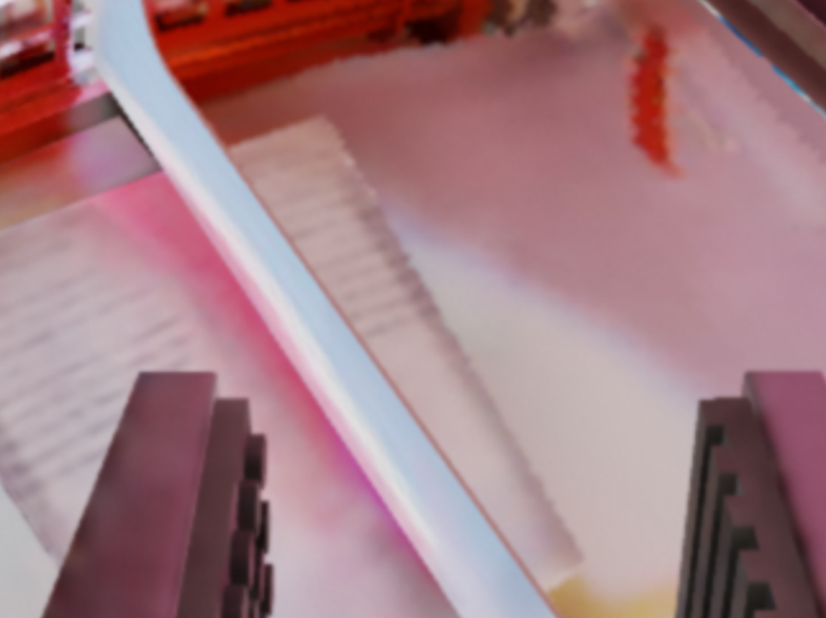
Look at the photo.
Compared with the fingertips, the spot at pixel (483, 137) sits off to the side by six millimetres right.
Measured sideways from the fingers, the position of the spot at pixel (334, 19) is sixteen millimetres left.
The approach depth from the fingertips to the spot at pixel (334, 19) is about one hundred forty-four millimetres.
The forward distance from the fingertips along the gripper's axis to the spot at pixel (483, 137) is one hundred eleven millimetres.
